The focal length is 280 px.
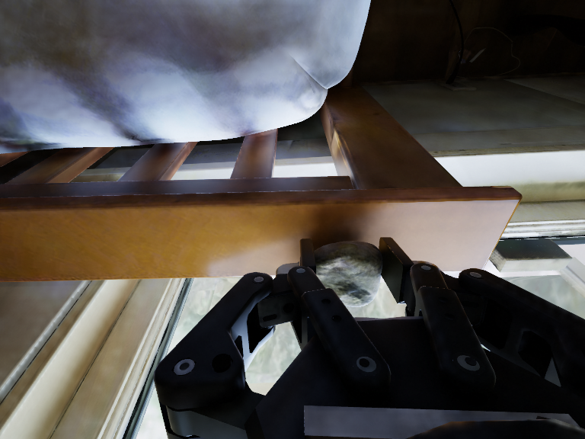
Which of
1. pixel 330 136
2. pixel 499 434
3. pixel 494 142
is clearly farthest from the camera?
pixel 494 142

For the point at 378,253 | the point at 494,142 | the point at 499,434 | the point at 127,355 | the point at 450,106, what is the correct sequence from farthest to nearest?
the point at 450,106
the point at 494,142
the point at 127,355
the point at 378,253
the point at 499,434

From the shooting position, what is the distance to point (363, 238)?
7.08 inches

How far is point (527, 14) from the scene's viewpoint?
79.9cm

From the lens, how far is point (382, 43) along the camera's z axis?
34.76 inches

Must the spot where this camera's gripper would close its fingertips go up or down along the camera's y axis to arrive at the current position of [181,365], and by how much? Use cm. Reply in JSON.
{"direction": "down", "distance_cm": 1.9}

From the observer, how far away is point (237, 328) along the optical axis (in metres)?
0.10

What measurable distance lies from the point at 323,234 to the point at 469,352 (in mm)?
111

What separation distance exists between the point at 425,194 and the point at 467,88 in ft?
2.90

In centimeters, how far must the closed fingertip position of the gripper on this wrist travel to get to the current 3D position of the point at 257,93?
15.6

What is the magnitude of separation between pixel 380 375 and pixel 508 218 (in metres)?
0.16

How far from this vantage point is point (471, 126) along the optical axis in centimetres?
59.1

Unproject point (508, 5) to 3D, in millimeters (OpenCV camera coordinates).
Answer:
(642, -635, 828)

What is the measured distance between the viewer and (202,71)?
0.22 m

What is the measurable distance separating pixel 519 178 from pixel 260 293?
1.504ft

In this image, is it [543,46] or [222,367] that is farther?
[543,46]

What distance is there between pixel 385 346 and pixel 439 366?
1.6cm

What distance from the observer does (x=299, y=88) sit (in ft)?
0.79

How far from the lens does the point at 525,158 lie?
385 millimetres

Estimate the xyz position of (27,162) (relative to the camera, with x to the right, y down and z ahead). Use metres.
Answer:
(-0.510, -0.109, 0.535)

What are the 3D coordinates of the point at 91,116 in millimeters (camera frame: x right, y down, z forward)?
(-174, -89, 241)

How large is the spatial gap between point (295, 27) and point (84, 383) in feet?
1.13

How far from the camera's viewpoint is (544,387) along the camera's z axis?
0.07 meters

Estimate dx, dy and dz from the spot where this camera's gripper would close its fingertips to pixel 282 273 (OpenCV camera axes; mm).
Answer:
(-36, 5, -38)

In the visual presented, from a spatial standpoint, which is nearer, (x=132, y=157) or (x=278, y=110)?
(x=278, y=110)

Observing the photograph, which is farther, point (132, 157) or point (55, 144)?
point (132, 157)

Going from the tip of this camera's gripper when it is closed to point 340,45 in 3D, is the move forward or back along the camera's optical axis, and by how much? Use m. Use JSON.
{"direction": "forward", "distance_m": 0.059}
